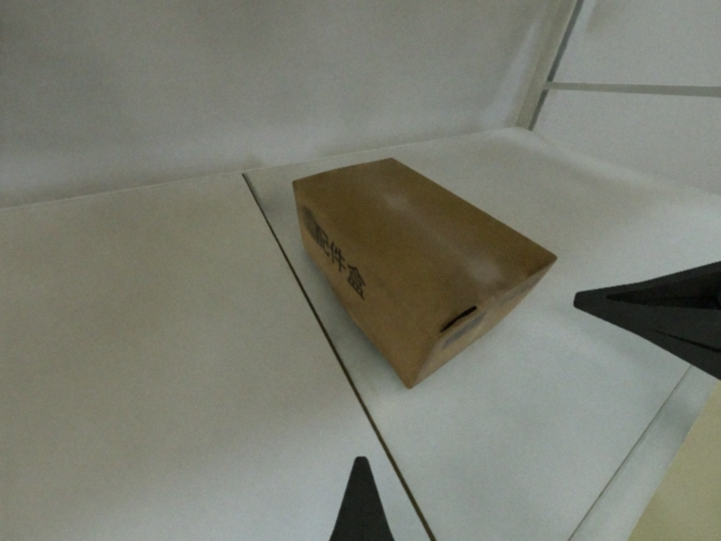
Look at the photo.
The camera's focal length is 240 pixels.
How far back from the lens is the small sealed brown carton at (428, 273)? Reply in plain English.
Approximately 13.7 cm.

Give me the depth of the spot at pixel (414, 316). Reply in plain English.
About 11.8 cm.

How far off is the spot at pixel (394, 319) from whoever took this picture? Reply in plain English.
Roughly 13.5 cm.

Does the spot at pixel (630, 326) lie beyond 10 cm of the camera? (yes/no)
Yes

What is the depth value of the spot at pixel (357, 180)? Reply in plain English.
I'd estimate 20.1 cm.

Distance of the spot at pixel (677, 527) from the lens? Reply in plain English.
I'd say 70.4 cm.

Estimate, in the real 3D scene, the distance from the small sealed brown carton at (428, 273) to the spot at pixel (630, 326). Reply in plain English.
12.5 cm

